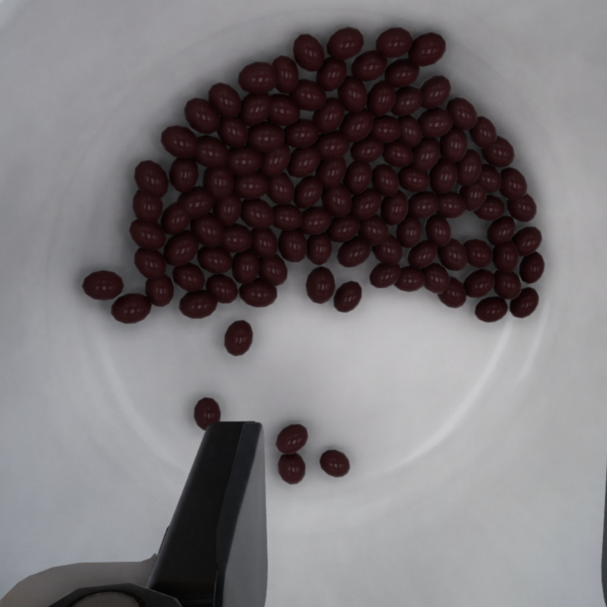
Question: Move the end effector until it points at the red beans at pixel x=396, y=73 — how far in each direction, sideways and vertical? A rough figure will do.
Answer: The alignment correction needed for the red beans at pixel x=396, y=73 in the gripper's frame is 0 cm left and 5 cm up.

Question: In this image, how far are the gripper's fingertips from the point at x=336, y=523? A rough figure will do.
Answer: Measured from the fingertips, the point at x=336, y=523 is 9 cm away.

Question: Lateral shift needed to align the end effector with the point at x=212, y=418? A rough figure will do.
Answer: The left/right displacement of the point at x=212, y=418 relative to the tool tip is 4 cm left.

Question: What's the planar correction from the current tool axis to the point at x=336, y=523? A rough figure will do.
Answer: The alignment correction needed for the point at x=336, y=523 in the tool frame is 1 cm left and 4 cm down.

